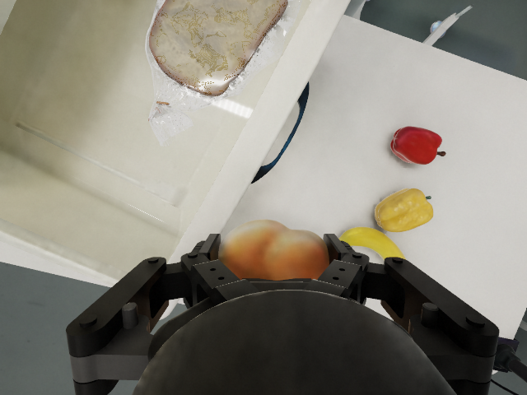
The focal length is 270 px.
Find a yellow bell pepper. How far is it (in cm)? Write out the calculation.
Location: (413, 205)
Opposite edges: (396, 191), (412, 229)
Size in the image = √((412 − 396)² + (229 − 191)²) = 41 px
Physical size ≈ 7.2 cm
Depth = focal length × physical size / size in the image = 270 × 7.2 / 41 = 47.4 cm
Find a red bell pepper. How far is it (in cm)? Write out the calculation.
Location: (418, 148)
Opposite edges: (415, 163), (421, 127)
Size in the image = √((421 − 415)² + (163 − 127)²) = 36 px
Physical size ≈ 6.3 cm
Depth = focal length × physical size / size in the image = 270 × 6.3 / 36 = 47.2 cm
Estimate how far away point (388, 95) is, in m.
0.507
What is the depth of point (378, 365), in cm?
4.0
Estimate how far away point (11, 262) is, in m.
0.498
